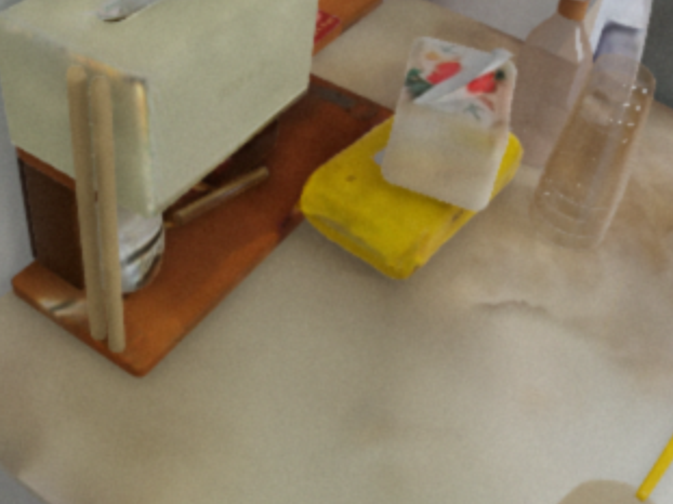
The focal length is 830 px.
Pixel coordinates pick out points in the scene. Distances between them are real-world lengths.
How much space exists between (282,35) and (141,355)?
0.25 metres

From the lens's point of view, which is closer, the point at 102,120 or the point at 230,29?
the point at 102,120

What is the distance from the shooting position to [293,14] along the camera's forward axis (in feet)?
1.78

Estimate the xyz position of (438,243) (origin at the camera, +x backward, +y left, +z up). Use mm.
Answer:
(-692, -85, 7)

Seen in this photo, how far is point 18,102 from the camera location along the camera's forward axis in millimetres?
498

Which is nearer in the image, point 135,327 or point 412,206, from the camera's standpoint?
point 135,327

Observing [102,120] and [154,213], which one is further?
[154,213]

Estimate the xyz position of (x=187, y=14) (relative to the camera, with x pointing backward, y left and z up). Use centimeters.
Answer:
(-48.3, 8.8, 14.4)

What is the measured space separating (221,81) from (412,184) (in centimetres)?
21.2

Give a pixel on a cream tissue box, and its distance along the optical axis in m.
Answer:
(226,59), 0.493 m

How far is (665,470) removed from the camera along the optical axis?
59.1 cm

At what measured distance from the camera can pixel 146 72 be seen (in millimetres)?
435

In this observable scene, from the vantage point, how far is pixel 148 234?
0.59 m

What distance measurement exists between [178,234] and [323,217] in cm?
12.0

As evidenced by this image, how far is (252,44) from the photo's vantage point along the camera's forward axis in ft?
1.68

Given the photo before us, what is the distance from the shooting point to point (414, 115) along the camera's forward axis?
622 millimetres

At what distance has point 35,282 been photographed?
0.62 metres
